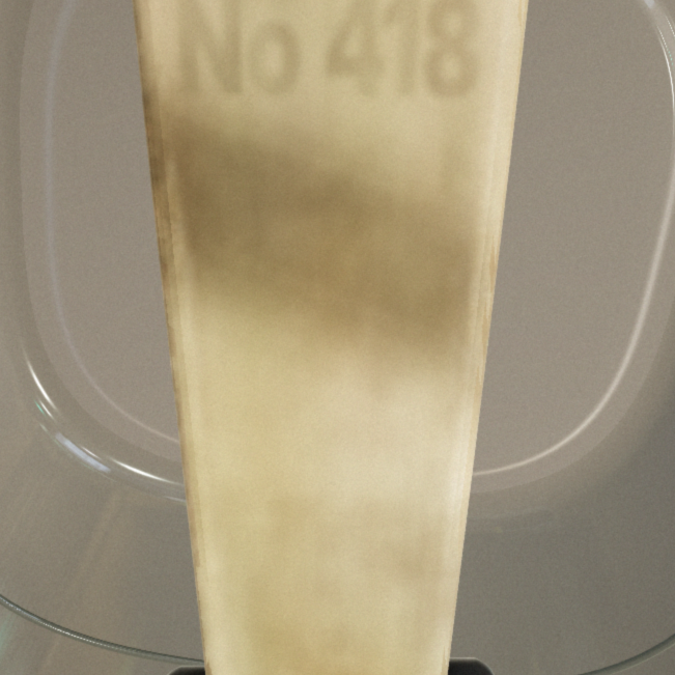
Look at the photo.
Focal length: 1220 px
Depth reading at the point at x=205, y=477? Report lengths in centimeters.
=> 7.5 centimetres
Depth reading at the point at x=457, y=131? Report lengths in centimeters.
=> 6.4 centimetres
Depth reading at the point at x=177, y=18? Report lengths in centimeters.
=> 6.1 centimetres
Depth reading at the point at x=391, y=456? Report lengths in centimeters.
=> 7.4 centimetres
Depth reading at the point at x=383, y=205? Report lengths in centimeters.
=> 6.6 centimetres
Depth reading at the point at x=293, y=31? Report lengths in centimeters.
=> 6.2 centimetres
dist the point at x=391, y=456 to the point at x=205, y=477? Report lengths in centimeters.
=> 1.1 centimetres
